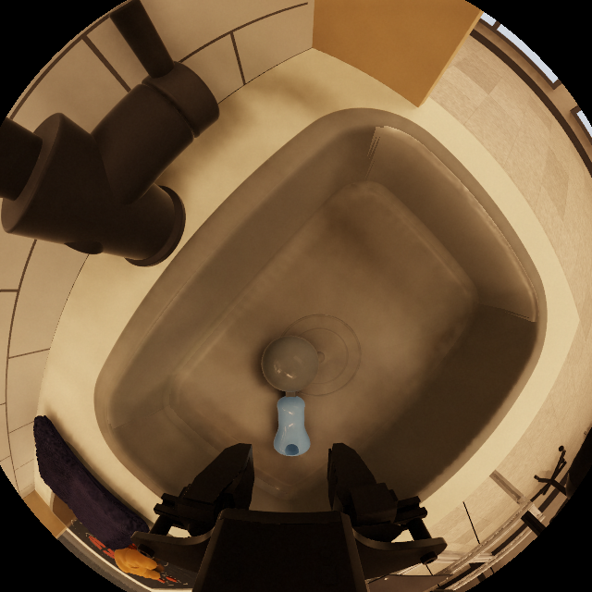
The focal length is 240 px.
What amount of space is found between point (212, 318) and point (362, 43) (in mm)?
179

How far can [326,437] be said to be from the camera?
0.150m

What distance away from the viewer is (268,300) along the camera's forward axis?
149 mm

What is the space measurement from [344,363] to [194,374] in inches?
4.13

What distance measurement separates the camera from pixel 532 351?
82 millimetres

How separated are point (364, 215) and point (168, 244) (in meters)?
0.122

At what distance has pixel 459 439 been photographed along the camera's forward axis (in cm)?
9.0

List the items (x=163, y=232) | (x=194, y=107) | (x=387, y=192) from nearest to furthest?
(x=194, y=107) → (x=163, y=232) → (x=387, y=192)

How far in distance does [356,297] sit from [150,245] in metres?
0.121

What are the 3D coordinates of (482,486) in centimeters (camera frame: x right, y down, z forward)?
(114.4, 116.7, 76.6)

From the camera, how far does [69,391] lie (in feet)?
0.288

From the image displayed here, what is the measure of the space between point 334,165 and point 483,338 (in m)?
0.147

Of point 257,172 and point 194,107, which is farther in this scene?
point 257,172

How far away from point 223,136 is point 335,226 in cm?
9.0

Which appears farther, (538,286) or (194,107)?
(538,286)

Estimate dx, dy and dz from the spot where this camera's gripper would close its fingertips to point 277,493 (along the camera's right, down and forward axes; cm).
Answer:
(-1.2, 7.9, 4.7)

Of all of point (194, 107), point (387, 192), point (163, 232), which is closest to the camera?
point (194, 107)

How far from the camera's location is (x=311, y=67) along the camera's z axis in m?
0.085

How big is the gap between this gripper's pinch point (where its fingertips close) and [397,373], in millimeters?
95

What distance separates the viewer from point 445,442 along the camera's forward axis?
96 millimetres

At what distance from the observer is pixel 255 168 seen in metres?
0.086

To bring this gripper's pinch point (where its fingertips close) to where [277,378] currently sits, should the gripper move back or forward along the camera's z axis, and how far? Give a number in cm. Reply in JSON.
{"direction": "forward", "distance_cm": 3.2}

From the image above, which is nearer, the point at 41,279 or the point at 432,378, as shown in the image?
the point at 41,279

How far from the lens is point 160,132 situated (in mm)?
43

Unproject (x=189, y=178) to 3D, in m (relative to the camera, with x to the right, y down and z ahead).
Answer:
(-0.046, -0.051, 0.086)

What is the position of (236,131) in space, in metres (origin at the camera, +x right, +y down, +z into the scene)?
(-0.027, -0.074, 0.086)

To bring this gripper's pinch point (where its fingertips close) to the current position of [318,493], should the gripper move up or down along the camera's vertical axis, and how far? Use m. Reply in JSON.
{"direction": "down", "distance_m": 0.069}
